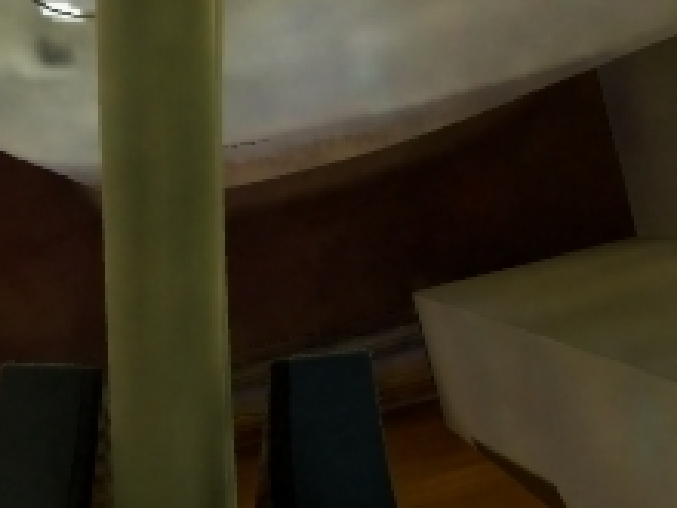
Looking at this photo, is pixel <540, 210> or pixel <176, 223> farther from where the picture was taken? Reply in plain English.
That's pixel <540, 210>.
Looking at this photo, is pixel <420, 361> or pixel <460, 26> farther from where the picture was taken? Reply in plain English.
That's pixel <420, 361>.
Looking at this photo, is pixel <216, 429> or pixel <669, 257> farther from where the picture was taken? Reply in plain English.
That's pixel <669, 257>.
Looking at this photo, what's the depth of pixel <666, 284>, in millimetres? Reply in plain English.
734 mm.
